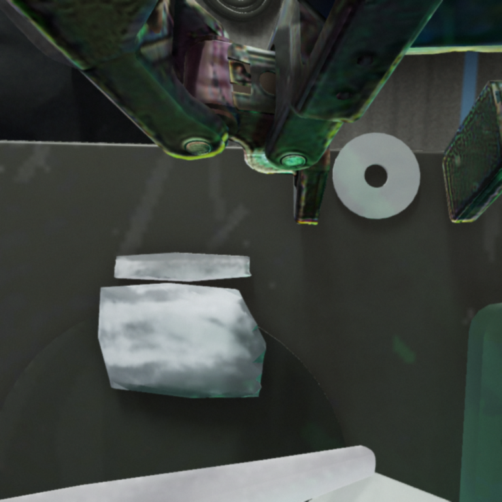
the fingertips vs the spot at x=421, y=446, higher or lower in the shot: Higher.
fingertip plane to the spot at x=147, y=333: 1 centimetre.
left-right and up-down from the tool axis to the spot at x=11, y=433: Move 11 centimetres to the left and 6 centimetres down.
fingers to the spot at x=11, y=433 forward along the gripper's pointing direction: 3 centimetres.
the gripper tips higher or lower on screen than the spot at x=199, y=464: Higher.
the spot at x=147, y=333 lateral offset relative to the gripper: 7 centimetres to the left.
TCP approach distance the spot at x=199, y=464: 3 centimetres.
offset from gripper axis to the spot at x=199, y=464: 5 centimetres to the left / 7 centimetres down.
